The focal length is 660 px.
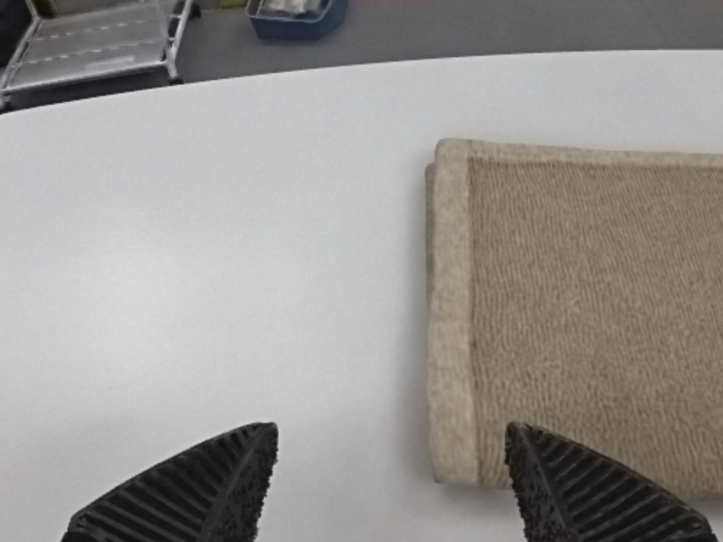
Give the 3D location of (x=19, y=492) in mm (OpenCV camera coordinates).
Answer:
(-125, 82, 212)

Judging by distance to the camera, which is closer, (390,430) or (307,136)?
(390,430)

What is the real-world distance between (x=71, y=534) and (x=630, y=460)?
164mm

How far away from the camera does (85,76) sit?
160.0 centimetres

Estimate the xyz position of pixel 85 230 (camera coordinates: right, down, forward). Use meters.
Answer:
(-0.127, -0.018, 0.286)

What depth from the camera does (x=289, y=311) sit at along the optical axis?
254mm

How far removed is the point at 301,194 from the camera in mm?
291

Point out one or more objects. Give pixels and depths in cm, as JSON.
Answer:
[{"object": "blue bin", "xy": [309, 29], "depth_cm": 172.1}, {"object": "rack", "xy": [89, 48], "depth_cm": 169.9}]

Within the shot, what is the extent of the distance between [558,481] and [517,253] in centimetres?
14.3

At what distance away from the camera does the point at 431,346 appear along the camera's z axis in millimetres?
224

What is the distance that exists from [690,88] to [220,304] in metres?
0.27

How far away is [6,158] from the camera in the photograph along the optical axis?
322mm

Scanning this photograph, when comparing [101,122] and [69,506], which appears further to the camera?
[101,122]

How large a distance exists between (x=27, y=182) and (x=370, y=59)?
1.49 metres

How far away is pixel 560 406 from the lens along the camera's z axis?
0.20 metres

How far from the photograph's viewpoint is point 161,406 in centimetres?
23.2

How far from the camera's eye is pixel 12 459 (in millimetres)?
220

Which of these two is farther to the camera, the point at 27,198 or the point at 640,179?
the point at 27,198
